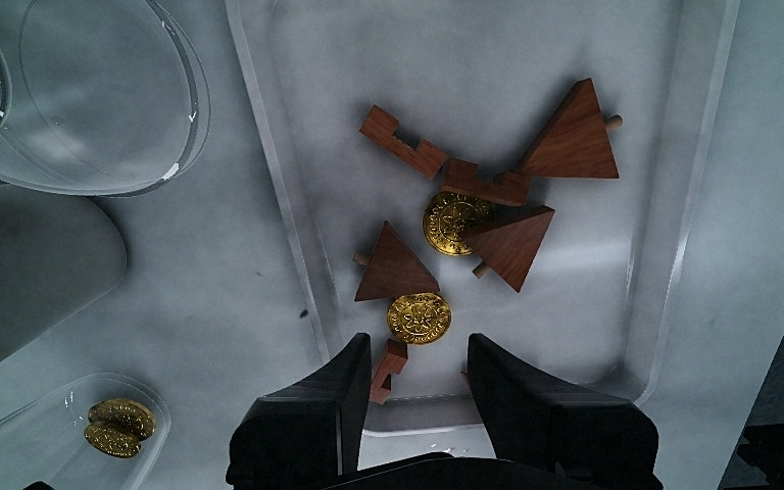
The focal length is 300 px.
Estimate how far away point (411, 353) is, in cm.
17.2
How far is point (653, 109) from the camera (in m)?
0.12
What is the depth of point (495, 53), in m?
0.12
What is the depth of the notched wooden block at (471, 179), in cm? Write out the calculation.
True size ≈ 3.7 cm
Opposite edges: (442, 172), (527, 193)
Size in pixels = sqrt((527 - 442)^2 + (193 - 172)^2) = 88 px
Depth = focal length * true size / size in pixels = 300 * 3.7 / 88 = 12.6 cm
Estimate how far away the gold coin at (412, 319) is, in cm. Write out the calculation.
True size ≈ 3.5 cm
Opposite edges: (386, 323), (451, 315)
Size in pixels = sqrt((451 - 386)^2 + (323 - 315)^2) = 65 px
Depth = focal length * true size / size in pixels = 300 * 3.5 / 65 = 16.2 cm
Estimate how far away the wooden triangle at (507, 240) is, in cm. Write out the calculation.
True size ≈ 3.1 cm
Opposite edges: (476, 226), (536, 253)
Size in pixels = sqrt((536 - 476)^2 + (253 - 226)^2) = 66 px
Depth = focal length * true size / size in pixels = 300 * 3.1 / 66 = 14.1 cm
